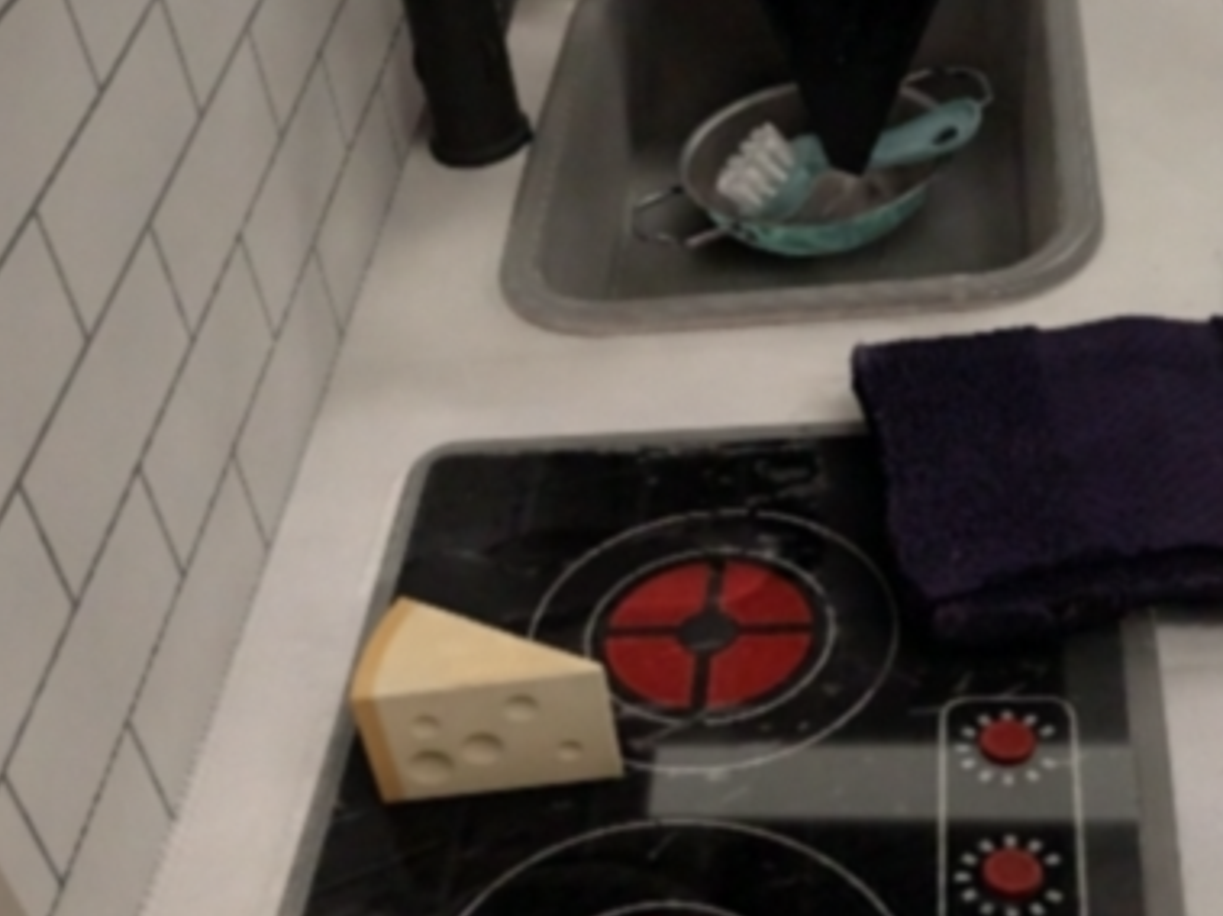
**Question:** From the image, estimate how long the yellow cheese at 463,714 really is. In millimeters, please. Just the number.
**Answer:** 58

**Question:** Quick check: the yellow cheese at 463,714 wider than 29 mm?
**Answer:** Yes

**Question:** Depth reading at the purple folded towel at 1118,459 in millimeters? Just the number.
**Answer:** 472

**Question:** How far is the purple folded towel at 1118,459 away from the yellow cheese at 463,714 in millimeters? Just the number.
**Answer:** 171

